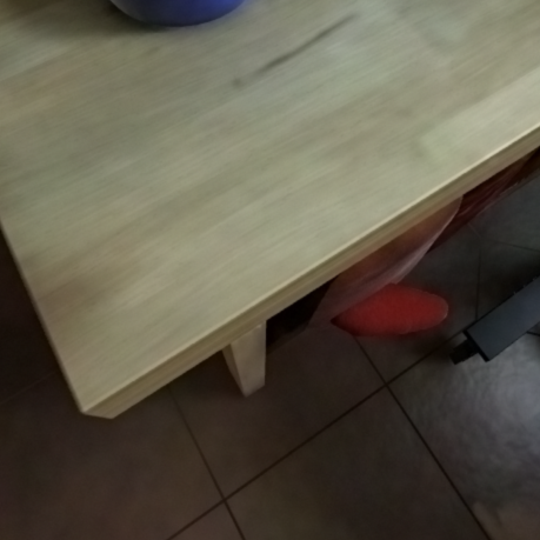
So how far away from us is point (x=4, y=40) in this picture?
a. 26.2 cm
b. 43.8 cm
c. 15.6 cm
a
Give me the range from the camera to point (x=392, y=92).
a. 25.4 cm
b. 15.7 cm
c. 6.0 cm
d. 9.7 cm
a
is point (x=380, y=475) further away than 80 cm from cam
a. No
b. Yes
b
